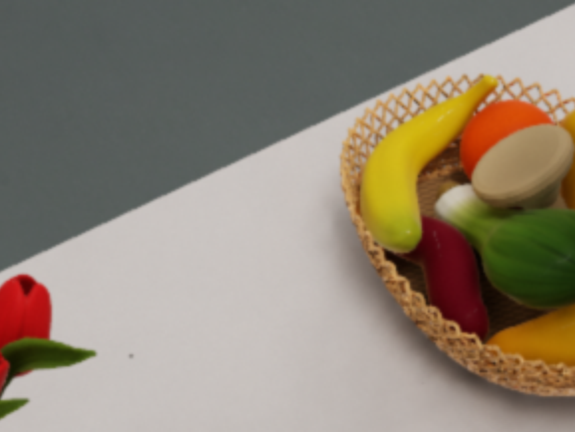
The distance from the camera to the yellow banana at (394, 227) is 1.19 metres.
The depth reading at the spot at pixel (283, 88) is 2.64 metres.
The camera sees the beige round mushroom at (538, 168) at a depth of 1.23 metres.
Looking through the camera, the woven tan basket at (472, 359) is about 1.17 metres away.
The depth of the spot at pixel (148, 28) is 2.73 metres.
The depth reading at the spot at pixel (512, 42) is 1.49 metres.
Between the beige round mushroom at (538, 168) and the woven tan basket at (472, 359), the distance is 0.15 metres.
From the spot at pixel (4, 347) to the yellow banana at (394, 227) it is 0.42 metres.
